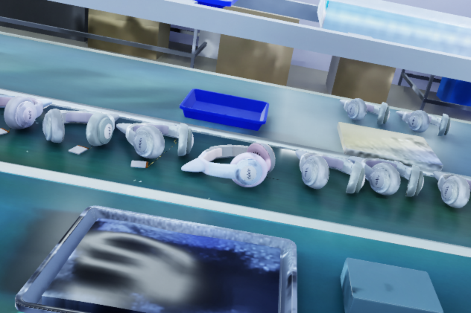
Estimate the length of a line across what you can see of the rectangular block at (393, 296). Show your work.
True size ≈ 17.4 cm
Edge pixels: (341, 287), (440, 304)
Size in the image = √((440 − 341)² + (304 − 287)²) = 100 px
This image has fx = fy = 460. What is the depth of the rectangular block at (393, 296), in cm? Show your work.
Depth = focal length × true size / size in the image = 460 × 17.4 / 100 = 80.0 cm
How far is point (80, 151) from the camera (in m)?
1.174
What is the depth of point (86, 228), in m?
0.880
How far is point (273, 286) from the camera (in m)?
0.809
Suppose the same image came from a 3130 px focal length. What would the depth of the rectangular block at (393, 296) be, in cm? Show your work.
Depth = focal length × true size / size in the image = 3130 × 17.4 / 100 = 544.6 cm
